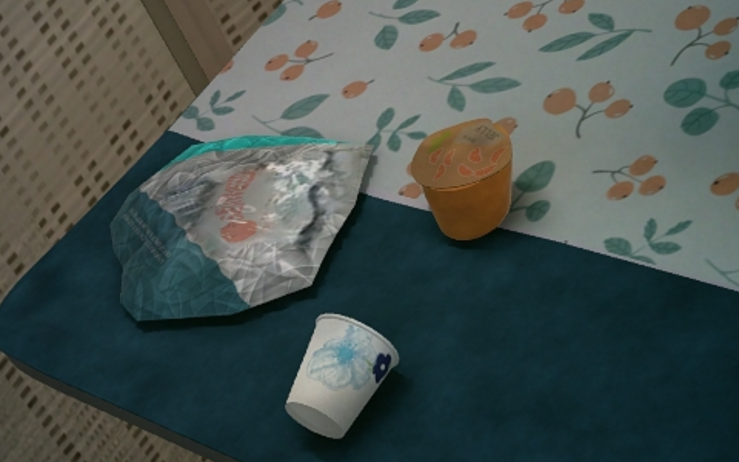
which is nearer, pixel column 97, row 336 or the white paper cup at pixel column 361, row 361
the white paper cup at pixel column 361, row 361
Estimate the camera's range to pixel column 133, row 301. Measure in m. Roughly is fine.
1.5 m
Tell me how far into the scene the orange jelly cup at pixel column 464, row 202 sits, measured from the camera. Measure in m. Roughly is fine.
1.4 m
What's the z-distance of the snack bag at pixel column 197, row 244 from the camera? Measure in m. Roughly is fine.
1.5 m
